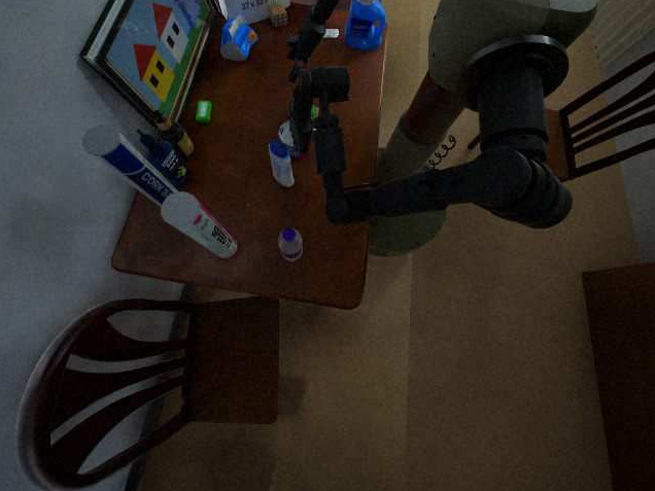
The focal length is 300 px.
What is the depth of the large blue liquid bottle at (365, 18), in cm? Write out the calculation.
True span ~ 14.3 cm
Endpoints: (349, 14), (385, 23)
Span in pixels = sqrt((385 - 349)**2 + (23 - 14)**2) = 37 px
Distance = focal length * true span / span in pixels = 300 * 14.3 / 37 = 115.9 cm
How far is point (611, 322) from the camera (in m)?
1.614
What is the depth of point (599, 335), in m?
1.682
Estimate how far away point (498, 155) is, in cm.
42.4
